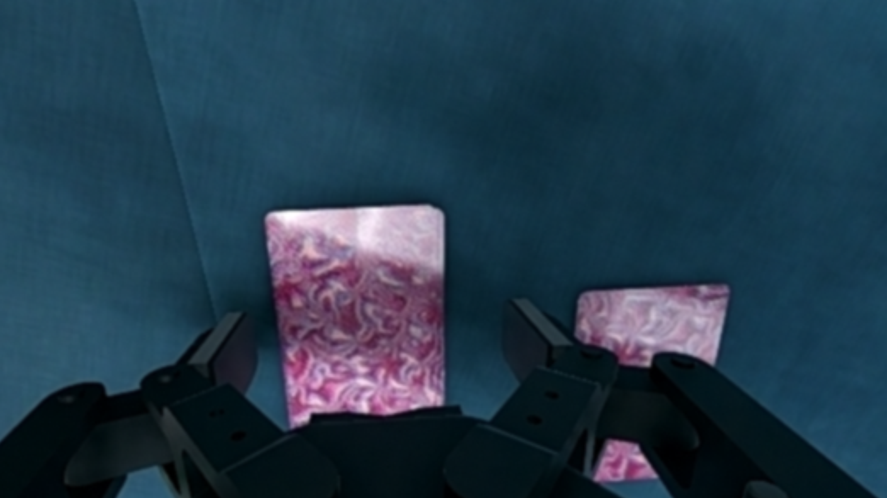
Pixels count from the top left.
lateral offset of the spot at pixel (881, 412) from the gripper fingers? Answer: right 21.0 cm
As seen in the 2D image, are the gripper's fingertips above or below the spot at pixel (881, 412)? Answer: above
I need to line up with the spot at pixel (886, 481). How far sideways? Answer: right 22.6 cm
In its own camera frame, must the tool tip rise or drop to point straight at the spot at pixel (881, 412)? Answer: down
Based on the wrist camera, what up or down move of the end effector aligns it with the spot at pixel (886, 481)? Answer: down 8.3 cm
